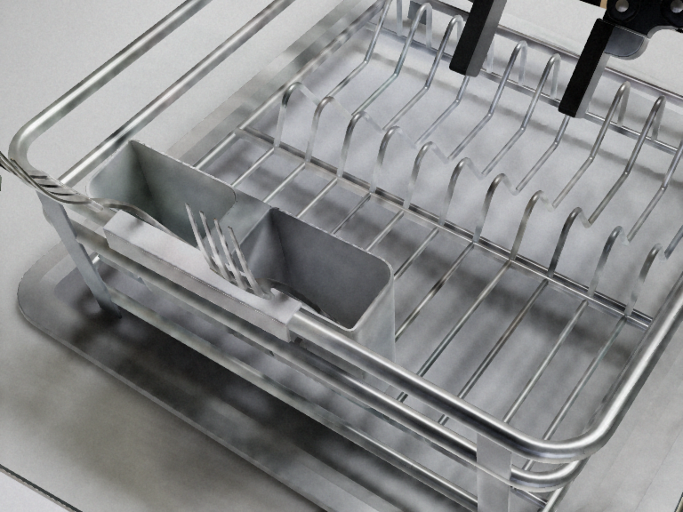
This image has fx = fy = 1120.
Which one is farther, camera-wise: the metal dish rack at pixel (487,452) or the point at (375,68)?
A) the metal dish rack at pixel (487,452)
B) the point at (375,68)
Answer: B
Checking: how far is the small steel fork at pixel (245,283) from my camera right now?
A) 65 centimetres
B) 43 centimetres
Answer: B
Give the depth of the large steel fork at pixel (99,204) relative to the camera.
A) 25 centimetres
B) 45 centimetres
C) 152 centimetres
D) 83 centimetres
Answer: B
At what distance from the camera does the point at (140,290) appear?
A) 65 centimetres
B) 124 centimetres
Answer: A
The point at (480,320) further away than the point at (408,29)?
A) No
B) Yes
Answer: A
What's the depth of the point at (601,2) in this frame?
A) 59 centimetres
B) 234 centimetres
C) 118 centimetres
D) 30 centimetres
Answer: C
